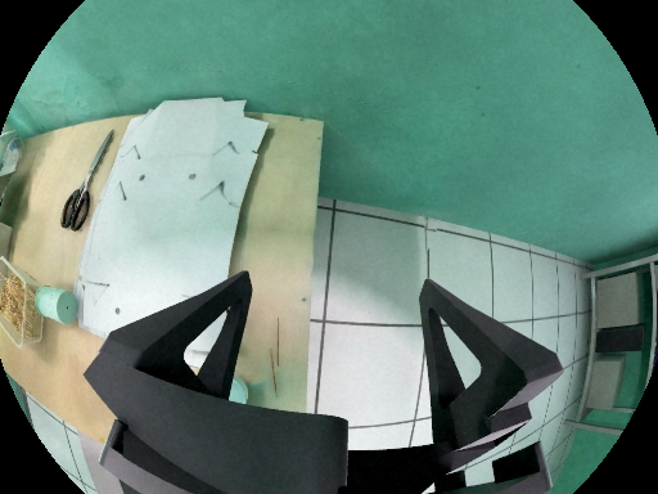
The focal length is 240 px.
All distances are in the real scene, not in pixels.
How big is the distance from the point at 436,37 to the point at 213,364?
0.35 m

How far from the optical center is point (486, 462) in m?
0.52

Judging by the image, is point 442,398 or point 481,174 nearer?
point 442,398

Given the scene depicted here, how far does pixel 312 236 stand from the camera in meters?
0.30

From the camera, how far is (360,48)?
0.712 feet

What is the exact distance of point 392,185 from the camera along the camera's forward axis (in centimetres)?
53.8

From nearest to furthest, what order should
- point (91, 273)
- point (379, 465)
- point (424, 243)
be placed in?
point (379, 465) → point (91, 273) → point (424, 243)

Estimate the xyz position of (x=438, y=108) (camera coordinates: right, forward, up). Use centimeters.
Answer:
(16.5, 29.2, 20.8)

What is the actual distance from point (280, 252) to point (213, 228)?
0.09 m

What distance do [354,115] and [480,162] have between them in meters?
0.27

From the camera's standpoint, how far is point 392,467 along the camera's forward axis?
56 millimetres

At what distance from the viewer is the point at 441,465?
0.188 feet

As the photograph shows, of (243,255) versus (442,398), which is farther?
(243,255)

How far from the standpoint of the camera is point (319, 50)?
22.5cm

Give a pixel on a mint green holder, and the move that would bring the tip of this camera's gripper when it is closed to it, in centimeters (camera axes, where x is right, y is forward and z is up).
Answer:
(66, 311), offset (-37.1, 6.0, -7.2)

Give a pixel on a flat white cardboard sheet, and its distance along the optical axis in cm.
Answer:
(174,234), 25.2 cm

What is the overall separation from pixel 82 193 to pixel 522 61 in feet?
2.19

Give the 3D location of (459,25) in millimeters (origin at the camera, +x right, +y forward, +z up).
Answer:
(145, 154, 246)

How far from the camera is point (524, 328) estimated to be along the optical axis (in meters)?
0.68

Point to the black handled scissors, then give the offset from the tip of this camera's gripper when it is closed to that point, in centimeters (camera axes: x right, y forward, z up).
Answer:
(71, 215), offset (-42.3, 10.5, 7.0)
